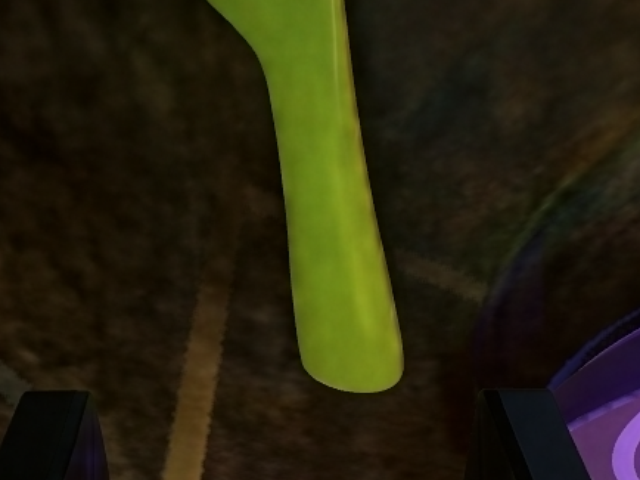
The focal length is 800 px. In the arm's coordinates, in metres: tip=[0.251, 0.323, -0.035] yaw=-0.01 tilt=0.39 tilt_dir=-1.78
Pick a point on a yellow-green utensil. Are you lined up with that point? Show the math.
Yellow-green utensil: pixel (348, 303)
Where the gripper would land: (320, 112)
Gap right in the image ≈ 0.006 m
Gap up in the image ≈ -0.046 m
Image right, in the arm's axes = (cos(yaw), sin(yaw)) = (cos(-0.01), sin(-0.01)) = (1.000, -0.010)
Image up, in the arm's axes = (-sin(yaw), cos(yaw)) = (0.010, 1.000)
Move = gap right × image right + gap up × image up = 0.006 × (1.000, -0.010) + (-0.046) × (0.010, 1.000) = (0.006, -0.046) m
Goal = tip + move = (0.251, 0.323) + (0.006, -0.046) = (0.257, 0.277) m
Length of the move = √(0.006² + (-0.046)²) = 0.046 m
Lined up (within 0.02 m)? 0.046 ≥ 0.02, so no
